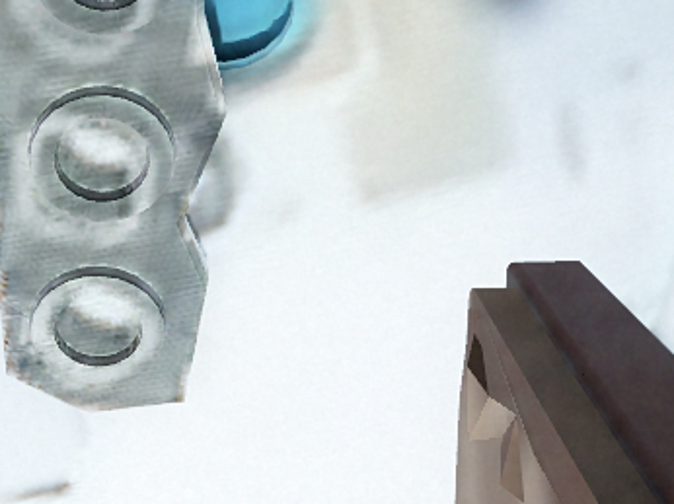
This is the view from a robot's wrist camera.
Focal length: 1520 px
Q1. How much distance separates the camera from the spot at pixel (10, 28) (m)?
A1. 0.095 m

Q2. How much distance separates the camera from the spot at pixel (78, 207) (m)?
A2. 0.102 m

Q3. How much distance separates the camera from the spot at pixel (133, 113) (m)?
A3. 0.098 m

Q4. How much distance separates the camera from the spot at pixel (470, 106) (m)?
A4. 0.104 m

Q5. How much distance separates the camera from the spot at pixel (293, 337) (m)?
A5. 0.113 m

Q6. How much distance separates the camera from the spot at pixel (258, 357) (m)?
A6. 0.114 m

Q7. Range to the spot at pixel (567, 362) (m)?
A7. 0.061 m

